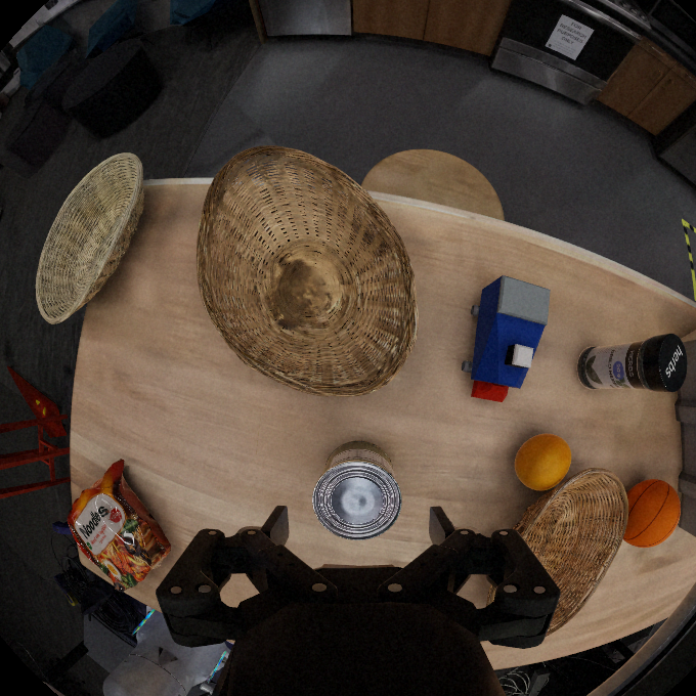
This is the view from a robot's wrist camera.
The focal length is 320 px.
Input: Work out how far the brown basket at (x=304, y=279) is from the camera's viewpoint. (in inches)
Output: 12.2 inches.
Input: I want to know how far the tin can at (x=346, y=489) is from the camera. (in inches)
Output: 8.8 inches.
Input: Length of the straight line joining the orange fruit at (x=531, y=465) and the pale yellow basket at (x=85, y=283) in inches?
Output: 22.0 inches.
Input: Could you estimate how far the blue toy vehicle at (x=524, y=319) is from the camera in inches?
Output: 9.3 inches.
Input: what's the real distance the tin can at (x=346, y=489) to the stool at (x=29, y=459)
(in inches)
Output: 66.0 inches.
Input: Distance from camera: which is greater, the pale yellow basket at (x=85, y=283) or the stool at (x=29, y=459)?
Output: The stool.
